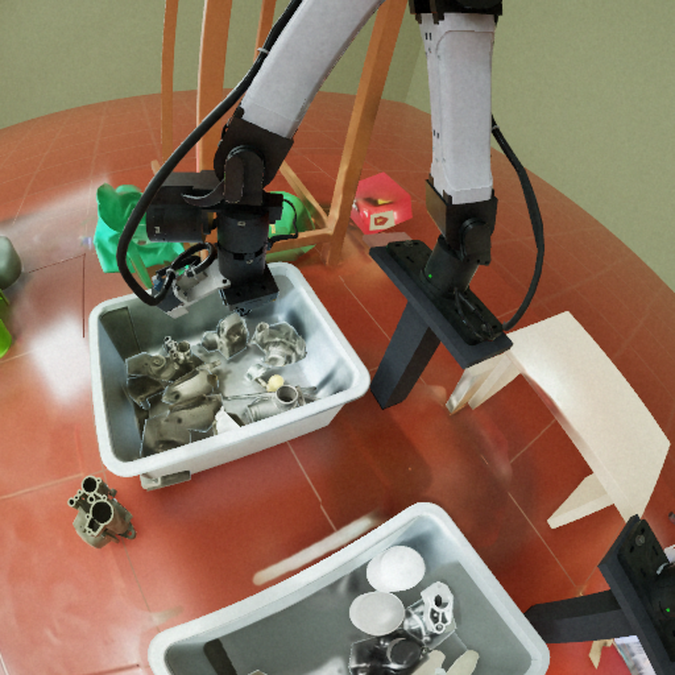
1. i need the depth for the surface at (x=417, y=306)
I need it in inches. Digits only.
17.1
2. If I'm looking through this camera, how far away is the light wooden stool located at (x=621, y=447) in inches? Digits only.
15.1
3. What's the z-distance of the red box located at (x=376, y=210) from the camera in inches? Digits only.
36.9
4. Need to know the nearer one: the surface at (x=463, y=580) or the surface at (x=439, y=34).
surface at (x=439, y=34)
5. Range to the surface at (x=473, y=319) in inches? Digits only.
16.4
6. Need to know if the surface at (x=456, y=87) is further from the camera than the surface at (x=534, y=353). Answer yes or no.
No
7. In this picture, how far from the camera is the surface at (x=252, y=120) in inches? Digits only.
9.5
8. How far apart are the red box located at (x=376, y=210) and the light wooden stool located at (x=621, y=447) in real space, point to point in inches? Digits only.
32.4
